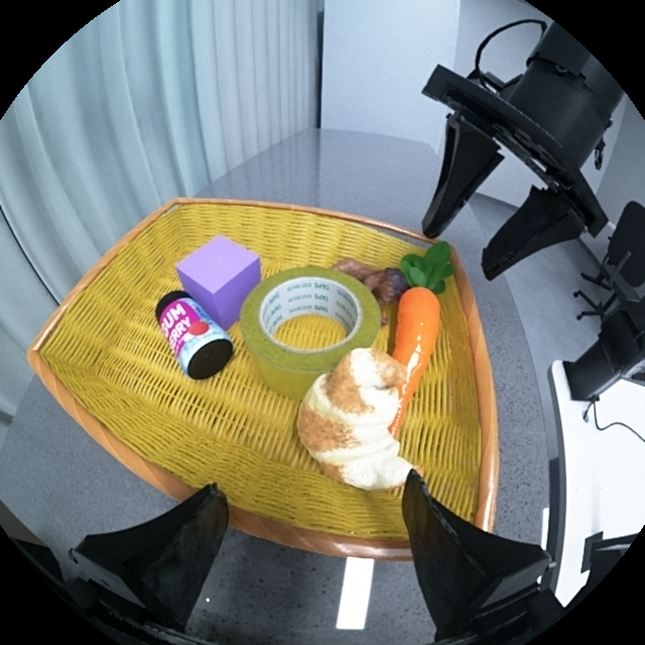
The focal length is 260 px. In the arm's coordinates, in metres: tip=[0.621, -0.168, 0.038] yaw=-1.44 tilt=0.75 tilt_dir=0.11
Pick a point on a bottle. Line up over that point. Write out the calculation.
Bottle: pixel (196, 332)
Spot straight below the gripper: (313, 505)
Error right in the picture ~ -0.089 m
Error up in the picture ~ 0.110 m
Picture right, in the arm's axes = (cos(yaw), sin(yaw)) = (cos(-1.44), sin(-1.44)) = (0.130, -0.991)
Picture up, in the arm's axes = (-sin(yaw), cos(yaw)) = (0.991, 0.130)
Move = error right * picture right + error up * picture up = -0.089 * (0.130, -0.991) + 0.110 * (0.991, 0.130) = (0.097, 0.102) m
New position = tip + move = (0.621, -0.168) + (0.097, 0.102) = (0.718, -0.066) m
Length of the move = sqrt(0.097**2 + 0.102**2) = 0.141 m
Lined up before the move (within 0.02 m)? 0.141 >= 0.02, so no
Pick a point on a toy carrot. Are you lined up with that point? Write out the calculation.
Toy carrot: pixel (413, 353)
Spot straight below the gripper: (313, 505)
Error right in the picture ~ 0.076 m
Error up in the picture ~ 0.107 m
Picture right, in the arm's axes = (cos(yaw), sin(yaw)) = (cos(-1.44), sin(-1.44)) = (0.130, -0.991)
Picture up, in the arm's axes = (-sin(yaw), cos(yaw)) = (0.991, 0.130)
Move = error right * picture right + error up * picture up = 0.076 * (0.130, -0.991) + 0.107 * (0.991, 0.130) = (0.116, -0.061) m
New position = tip + move = (0.621, -0.168) + (0.116, -0.061) = (0.737, -0.229) m
Length of the move = sqrt(0.116**2 + (-0.061)**2) = 0.131 m
Lined up (within 0.02 m)? 0.131 >= 0.02, so no
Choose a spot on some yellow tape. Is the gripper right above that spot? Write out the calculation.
Yellow tape: pixel (353, 315)
Spot straight below the gripper: (313, 505)
Error right in the picture ~ 0.030 m
Error up in the picture ~ 0.144 m
Picture right, in the arm's axes = (cos(yaw), sin(yaw)) = (cos(-1.44), sin(-1.44)) = (0.130, -0.991)
Picture up, in the arm's axes = (-sin(yaw), cos(yaw)) = (0.991, 0.130)
Move = error right * picture right + error up * picture up = 0.030 * (0.130, -0.991) + 0.144 * (0.991, 0.130) = (0.147, -0.011) m
New position = tip + move = (0.621, -0.168) + (0.147, -0.011) = (0.768, -0.179) m
Length of the move = sqrt(0.147**2 + (-0.011)**2) = 0.147 m
Lined up (within 0.02 m)? 0.147 >= 0.02, so no
